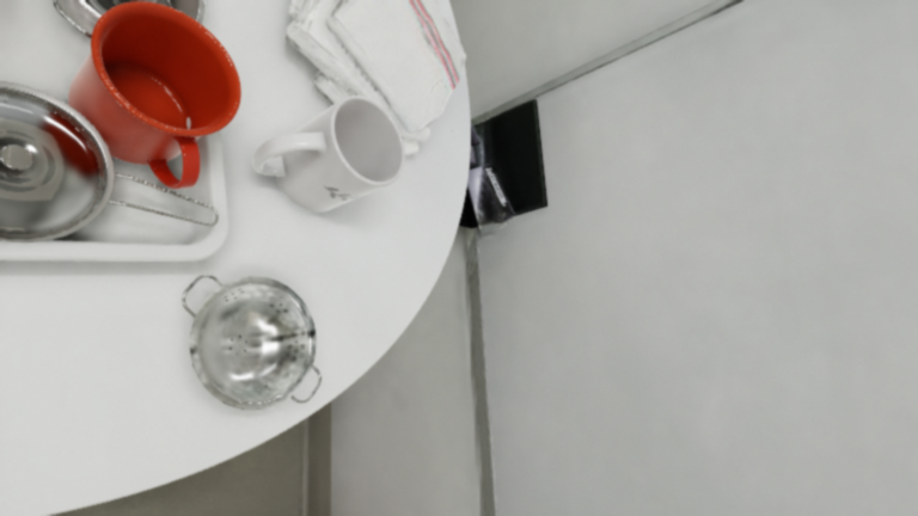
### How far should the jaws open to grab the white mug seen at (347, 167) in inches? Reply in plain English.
Edge to edge, the white mug seen at (347, 167) spans 3.0 in.

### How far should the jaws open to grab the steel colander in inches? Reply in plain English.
Edge to edge, the steel colander spans 3.9 in.

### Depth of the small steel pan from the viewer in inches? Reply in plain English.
The small steel pan appears at a camera distance of 13.3 in.

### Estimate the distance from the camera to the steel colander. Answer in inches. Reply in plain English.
The steel colander sits 16.5 in from the camera.

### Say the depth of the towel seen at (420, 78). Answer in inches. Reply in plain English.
The range from the camera to the towel seen at (420, 78) is 21.9 in.

